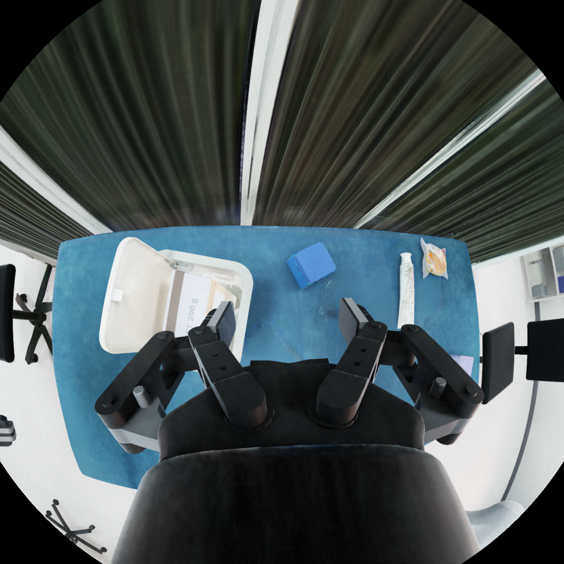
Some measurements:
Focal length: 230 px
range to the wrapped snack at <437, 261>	51.1 cm.
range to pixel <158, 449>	5.5 cm.
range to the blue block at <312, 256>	40.9 cm.
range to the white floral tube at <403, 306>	48.5 cm.
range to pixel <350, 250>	49.5 cm.
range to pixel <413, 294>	49.0 cm.
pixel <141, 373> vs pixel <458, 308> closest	Pixel <141, 373>.
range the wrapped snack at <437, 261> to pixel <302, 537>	64.9 cm.
